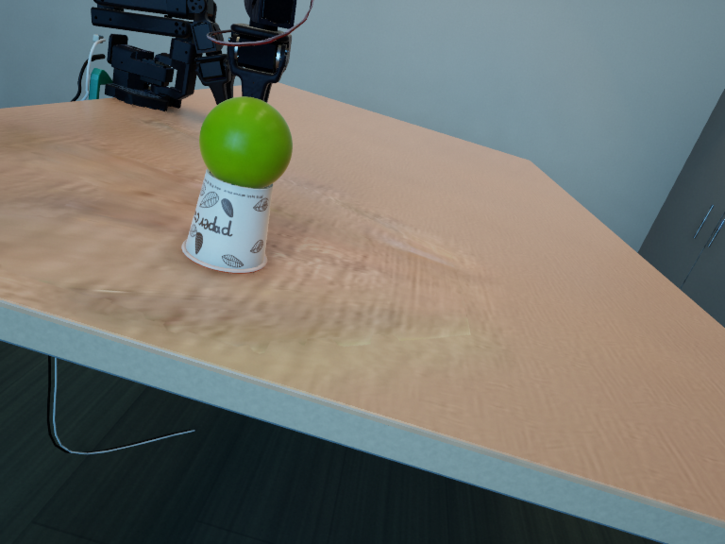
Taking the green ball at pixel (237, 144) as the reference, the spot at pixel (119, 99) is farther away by 17 inches.
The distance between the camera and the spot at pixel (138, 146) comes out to 23 inches.
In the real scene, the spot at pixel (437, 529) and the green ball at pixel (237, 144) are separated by 43 inches, point to point.
